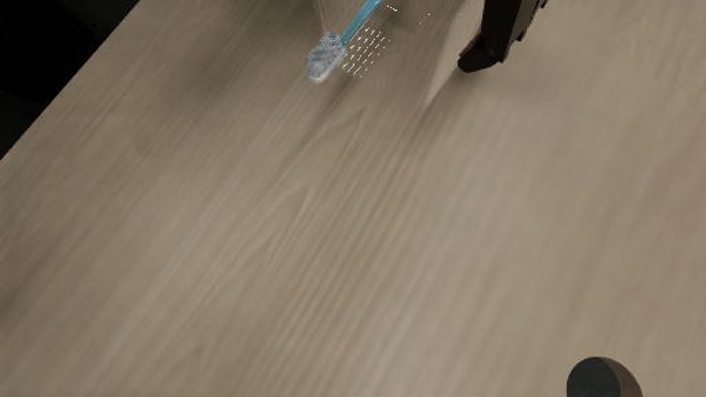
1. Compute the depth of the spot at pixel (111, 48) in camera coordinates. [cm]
33.6 centimetres
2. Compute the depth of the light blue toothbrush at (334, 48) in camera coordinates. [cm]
20.0 centimetres
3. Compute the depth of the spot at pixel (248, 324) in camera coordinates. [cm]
26.1 centimetres
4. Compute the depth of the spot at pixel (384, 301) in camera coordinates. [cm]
26.0 centimetres
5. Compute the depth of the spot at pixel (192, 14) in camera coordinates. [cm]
34.1 centimetres
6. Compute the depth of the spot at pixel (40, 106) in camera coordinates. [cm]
56.8 centimetres
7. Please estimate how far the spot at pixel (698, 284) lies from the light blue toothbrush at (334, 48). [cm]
30.7 centimetres
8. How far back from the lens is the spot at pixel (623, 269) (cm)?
25.7 centimetres
